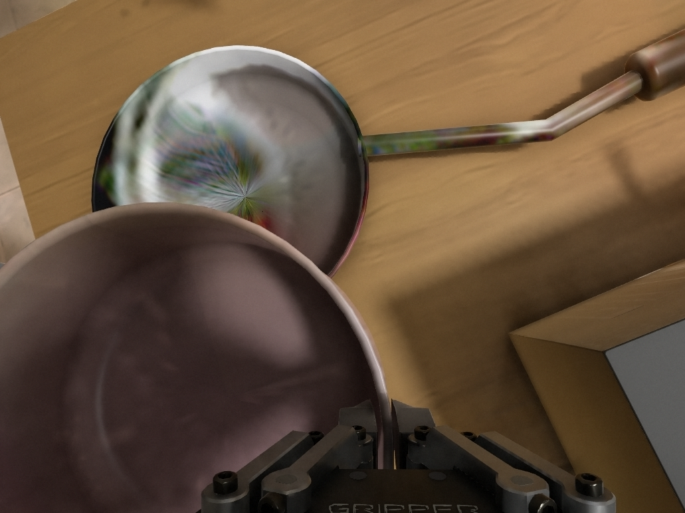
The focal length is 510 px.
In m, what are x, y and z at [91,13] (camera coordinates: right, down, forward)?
(-0.209, -0.203, 0.423)

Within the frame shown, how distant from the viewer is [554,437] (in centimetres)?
33.5

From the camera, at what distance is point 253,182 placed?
0.382 metres

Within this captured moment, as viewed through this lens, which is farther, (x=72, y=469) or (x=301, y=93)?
(x=301, y=93)

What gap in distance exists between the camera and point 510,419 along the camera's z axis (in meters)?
0.340

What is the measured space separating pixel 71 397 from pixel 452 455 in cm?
23.0

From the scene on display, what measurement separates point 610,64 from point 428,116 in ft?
0.425

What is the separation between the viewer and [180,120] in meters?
0.392

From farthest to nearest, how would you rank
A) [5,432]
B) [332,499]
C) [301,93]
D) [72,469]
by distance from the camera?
[301,93]
[72,469]
[5,432]
[332,499]

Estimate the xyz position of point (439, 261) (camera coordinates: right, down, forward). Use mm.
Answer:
(68, 4, 358)

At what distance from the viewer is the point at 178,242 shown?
0.863ft

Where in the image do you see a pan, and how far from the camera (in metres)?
(271,155), 0.383 metres

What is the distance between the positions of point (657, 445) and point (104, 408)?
0.875 feet

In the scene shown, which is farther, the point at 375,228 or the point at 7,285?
the point at 375,228

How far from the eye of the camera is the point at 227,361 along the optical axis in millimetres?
282

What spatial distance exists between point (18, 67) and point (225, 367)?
337mm

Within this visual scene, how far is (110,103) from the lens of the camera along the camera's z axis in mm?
411

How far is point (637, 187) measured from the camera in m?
0.344
